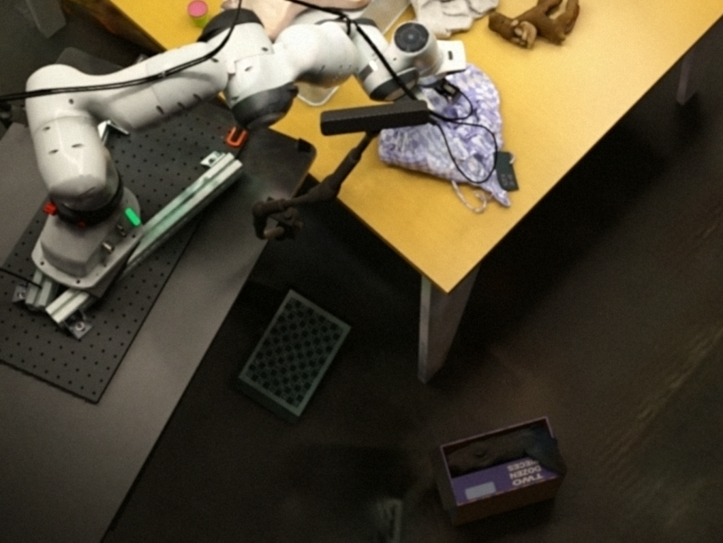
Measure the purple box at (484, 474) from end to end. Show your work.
True span ≈ 29.9 cm
Endpoints: (438, 488), (560, 453)
Apparent span = √((560 − 438)² + (488 − 453)²) = 127 px
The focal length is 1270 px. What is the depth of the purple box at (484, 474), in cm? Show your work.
Depth = focal length × true span ÷ apparent span = 1270 × 29.9 ÷ 127 = 299.0 cm
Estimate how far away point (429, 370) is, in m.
3.251
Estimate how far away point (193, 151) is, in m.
2.591
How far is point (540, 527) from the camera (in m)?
3.142
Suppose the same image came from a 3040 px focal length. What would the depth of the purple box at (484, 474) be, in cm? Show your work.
Depth = focal length × true span ÷ apparent span = 3040 × 29.9 ÷ 127 = 715.7 cm
